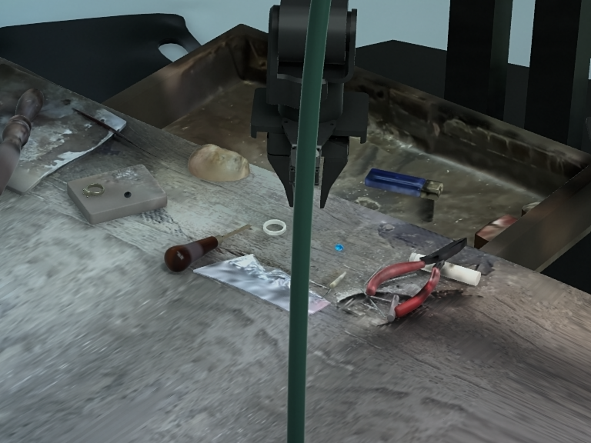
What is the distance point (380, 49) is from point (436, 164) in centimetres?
54.3

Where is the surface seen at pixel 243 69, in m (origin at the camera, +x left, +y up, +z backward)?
(0.058, 0.170, -2.509)

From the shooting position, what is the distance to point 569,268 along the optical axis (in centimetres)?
249.4

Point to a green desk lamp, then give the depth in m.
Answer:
[317, 44], 1.338 m

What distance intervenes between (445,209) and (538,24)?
0.26 metres

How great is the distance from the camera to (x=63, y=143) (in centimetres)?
218.3

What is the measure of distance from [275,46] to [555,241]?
43.4 centimetres

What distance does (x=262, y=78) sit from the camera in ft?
8.20

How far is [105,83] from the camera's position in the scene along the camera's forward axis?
3258 millimetres

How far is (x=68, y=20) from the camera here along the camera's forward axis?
3.41 m

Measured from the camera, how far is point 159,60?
3314 mm

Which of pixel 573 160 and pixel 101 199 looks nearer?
pixel 101 199

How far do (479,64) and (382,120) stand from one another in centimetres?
13.7

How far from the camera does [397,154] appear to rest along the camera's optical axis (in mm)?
2379

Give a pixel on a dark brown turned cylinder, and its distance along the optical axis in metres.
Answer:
(21, 131), 2.161 metres

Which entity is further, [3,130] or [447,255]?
[3,130]

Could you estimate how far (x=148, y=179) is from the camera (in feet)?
6.96

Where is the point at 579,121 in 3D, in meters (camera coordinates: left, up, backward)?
(-0.319, 0.113, -2.522)

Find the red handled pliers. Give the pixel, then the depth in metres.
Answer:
[400,269], 2.009 metres

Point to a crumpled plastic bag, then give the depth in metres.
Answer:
(242, 268), 2.021 metres

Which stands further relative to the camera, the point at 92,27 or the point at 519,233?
the point at 92,27
